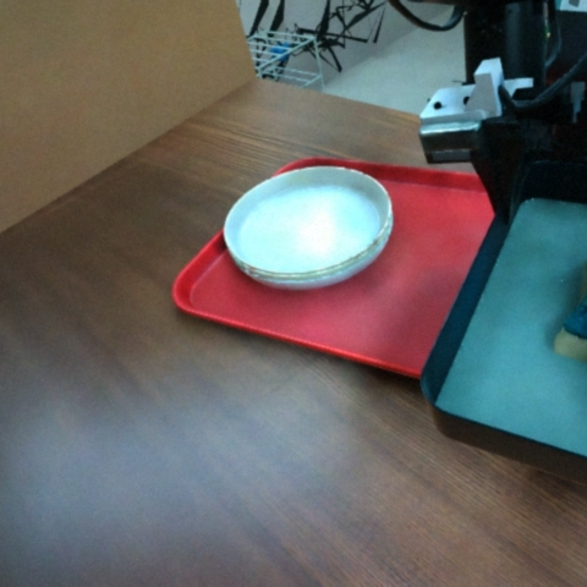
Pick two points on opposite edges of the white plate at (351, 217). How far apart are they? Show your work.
Physical size: about 18.5 cm
Edges: (226, 241), (389, 200)
Size in pixels = sqrt((389 - 226)^2 + (241 - 200)^2) = 168 px
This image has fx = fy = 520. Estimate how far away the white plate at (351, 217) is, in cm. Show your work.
Distance = focal length * physical size / size in pixels = 520 * 18.5 / 168 = 57.3 cm
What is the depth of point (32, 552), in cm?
38.0
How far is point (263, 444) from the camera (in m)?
0.42
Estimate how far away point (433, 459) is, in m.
0.39
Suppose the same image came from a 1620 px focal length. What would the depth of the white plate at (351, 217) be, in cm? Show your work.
Distance = focal length * physical size / size in pixels = 1620 * 18.5 / 168 = 178.4 cm
